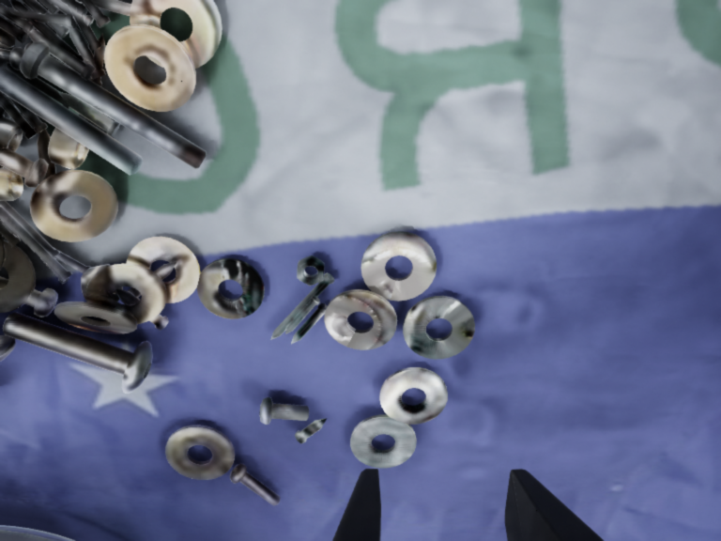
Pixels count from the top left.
Q: distance camera the washer at column 375, row 264
(in centimetres) Tell me briefly.
A: Approximately 13.6 cm.
Q: How far should the jaws open to grab the washer at column 375, row 264 (centimetres)? Tell me briefly.
A: Somewhere near 1.6 cm.
Q: I'm about to grab the metal washer at column 387, row 391. How wide is it (centimetres)? Tell me briefly.
A: Close to 1.6 cm.
Q: Tell me the distance between the camera and the metal washer at column 387, row 391. (in centimetres) Answer in a sentence.
A: Its depth is about 15.0 cm.
